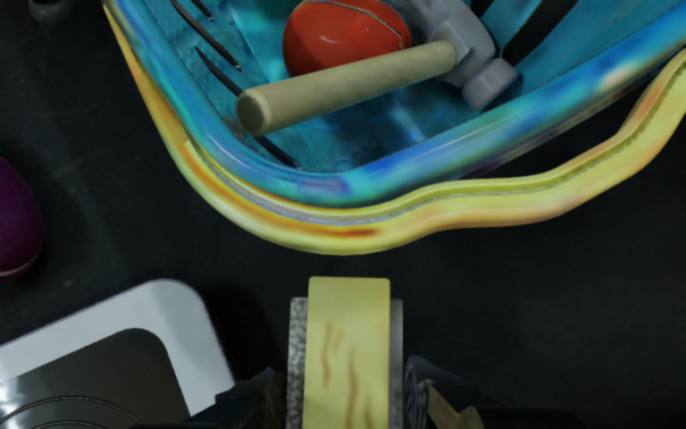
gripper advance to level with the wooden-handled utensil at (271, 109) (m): 0.005
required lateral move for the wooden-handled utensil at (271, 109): left
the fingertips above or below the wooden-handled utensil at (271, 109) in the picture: below
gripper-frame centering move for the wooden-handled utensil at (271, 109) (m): left by 0.023 and up by 0.086
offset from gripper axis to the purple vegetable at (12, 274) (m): left by 0.143 and up by 0.016
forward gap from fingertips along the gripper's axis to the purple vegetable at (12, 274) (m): 0.070
